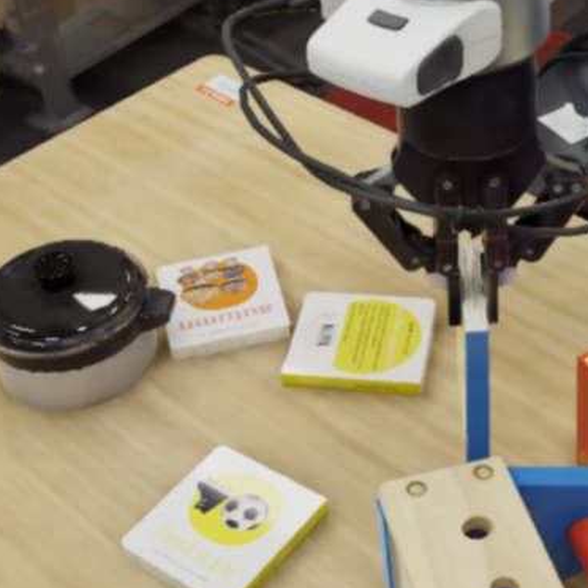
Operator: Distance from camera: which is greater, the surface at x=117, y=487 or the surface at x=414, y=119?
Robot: It's the surface at x=117, y=487.
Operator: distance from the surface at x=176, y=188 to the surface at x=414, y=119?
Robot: About 514 millimetres, straight-line.
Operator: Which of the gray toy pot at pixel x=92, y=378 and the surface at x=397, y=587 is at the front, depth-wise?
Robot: Going with the surface at x=397, y=587.
